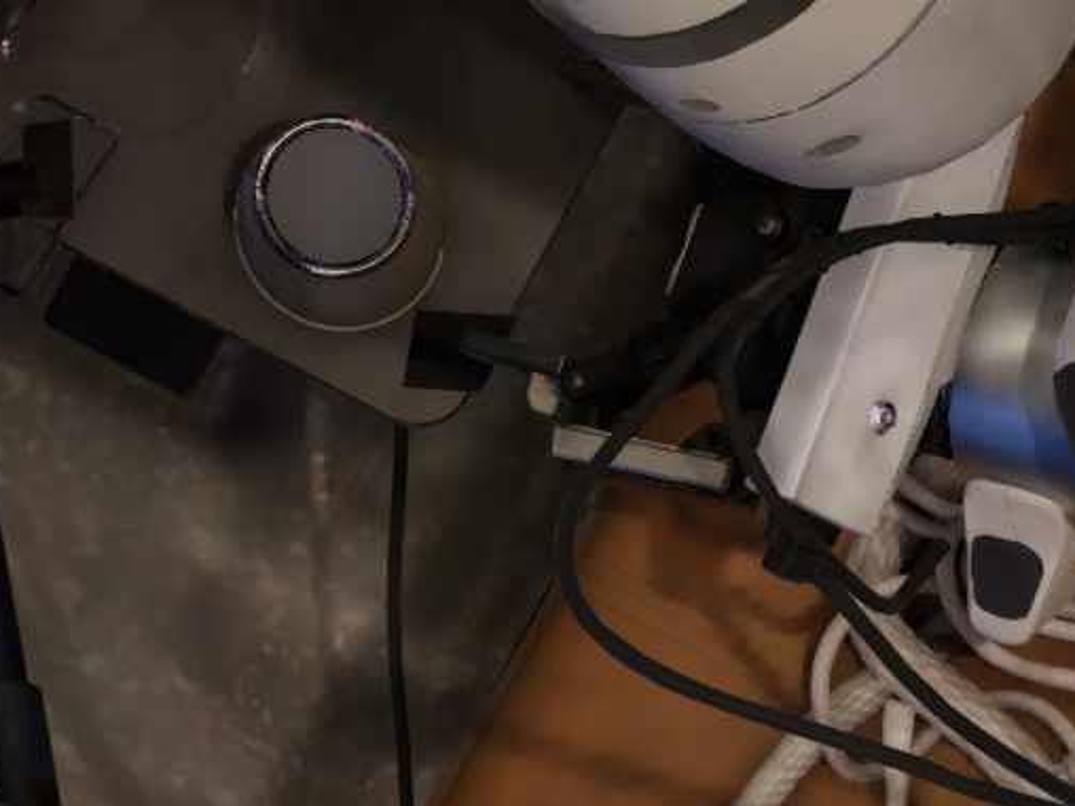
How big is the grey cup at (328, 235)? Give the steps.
True size ≈ 7.1 cm
Opposite edges: (266, 298), (414, 150)
Apparent size = √((414 - 266)² + (298 - 150)²) = 209 px
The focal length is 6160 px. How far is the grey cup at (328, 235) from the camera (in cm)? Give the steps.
Distance from the camera = focal length × true size / apparent size = 6160 × 7.1 / 209 = 209.3 cm
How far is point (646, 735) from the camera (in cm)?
202.8
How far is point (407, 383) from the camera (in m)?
2.016
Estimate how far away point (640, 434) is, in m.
2.052
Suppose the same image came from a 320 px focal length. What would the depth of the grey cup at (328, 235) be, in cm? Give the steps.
Distance from the camera = focal length × true size / apparent size = 320 × 7.1 / 209 = 10.9 cm
